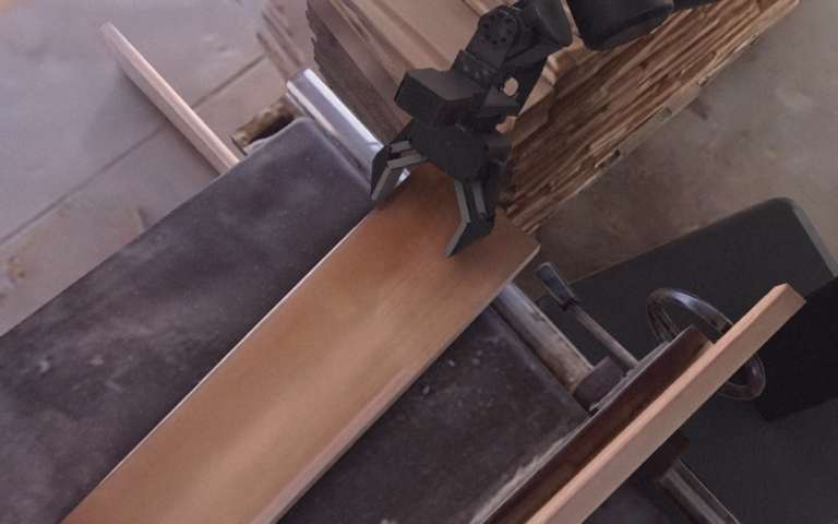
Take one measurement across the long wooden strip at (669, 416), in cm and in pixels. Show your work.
Physical size ≈ 3.4 cm
Edges: (654, 400), (679, 426)
Size in pixels = sqrt((679 - 654)^2 + (426 - 400)^2) = 36 px
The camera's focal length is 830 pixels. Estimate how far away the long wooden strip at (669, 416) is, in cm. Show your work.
Depth = focal length * physical size / size in pixels = 830 * 3.4 / 36 = 78.4 cm
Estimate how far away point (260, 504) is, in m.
0.729
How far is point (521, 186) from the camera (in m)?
1.246
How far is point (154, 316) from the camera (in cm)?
80.4
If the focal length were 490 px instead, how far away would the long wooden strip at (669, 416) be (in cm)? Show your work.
Depth = focal length * physical size / size in pixels = 490 * 3.4 / 36 = 46.3 cm
